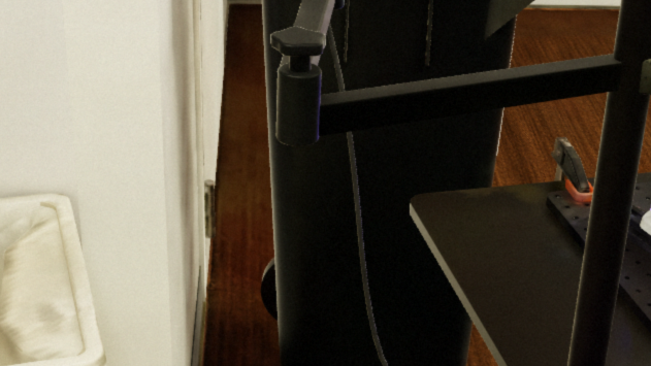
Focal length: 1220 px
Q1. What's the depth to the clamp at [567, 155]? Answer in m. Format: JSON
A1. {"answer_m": 1.44}

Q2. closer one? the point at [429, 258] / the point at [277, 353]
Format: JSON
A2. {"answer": "point at [429, 258]"}

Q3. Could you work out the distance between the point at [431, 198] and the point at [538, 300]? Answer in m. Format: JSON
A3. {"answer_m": 0.23}

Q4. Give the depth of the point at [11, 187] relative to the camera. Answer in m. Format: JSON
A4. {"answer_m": 1.68}

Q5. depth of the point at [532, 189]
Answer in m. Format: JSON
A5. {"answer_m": 1.46}

